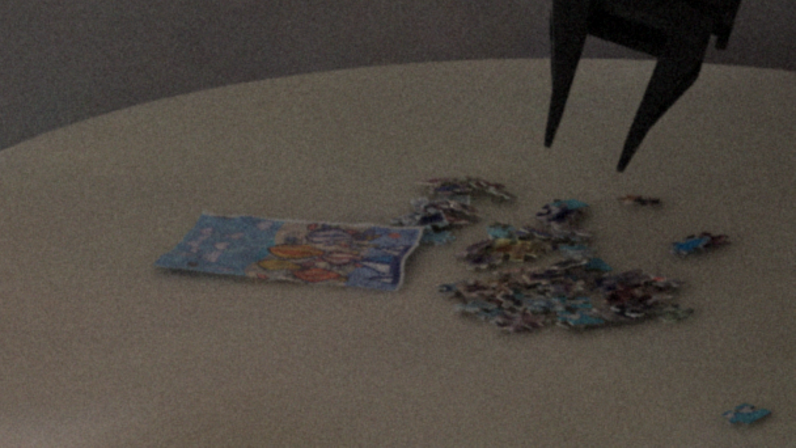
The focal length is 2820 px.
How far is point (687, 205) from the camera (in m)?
1.617
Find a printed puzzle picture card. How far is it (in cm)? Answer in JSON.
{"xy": [375, 250], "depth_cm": 153.5}
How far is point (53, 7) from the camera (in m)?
2.017
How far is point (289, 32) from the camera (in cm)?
208.6
